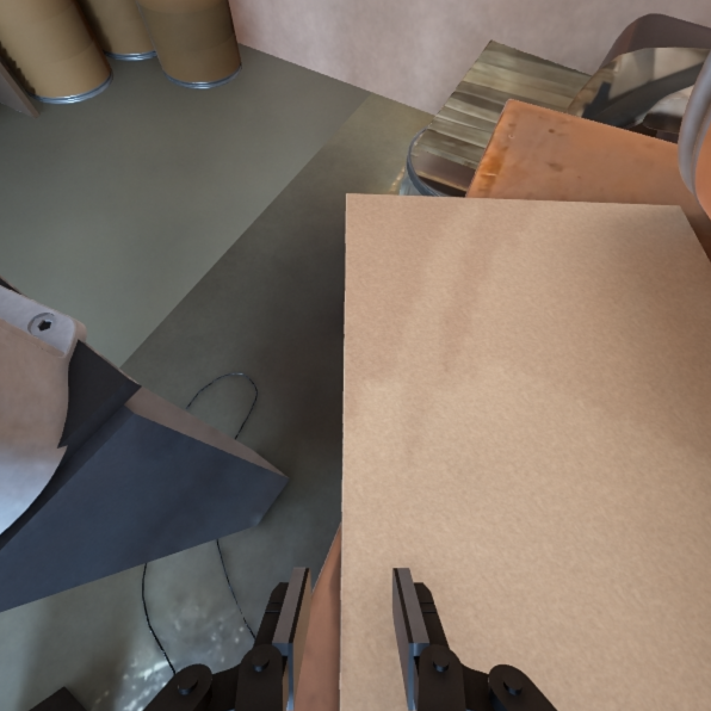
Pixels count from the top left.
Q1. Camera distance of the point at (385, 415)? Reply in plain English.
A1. Estimated at 8.4 in.

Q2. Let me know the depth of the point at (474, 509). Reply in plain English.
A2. The depth is 7.7 in.

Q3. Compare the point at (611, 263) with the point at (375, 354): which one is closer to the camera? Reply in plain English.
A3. The point at (375, 354), I think.

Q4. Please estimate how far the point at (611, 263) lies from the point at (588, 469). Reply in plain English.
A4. Roughly 6.7 in.

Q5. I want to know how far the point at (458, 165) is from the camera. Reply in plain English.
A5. Close to 36.6 in.

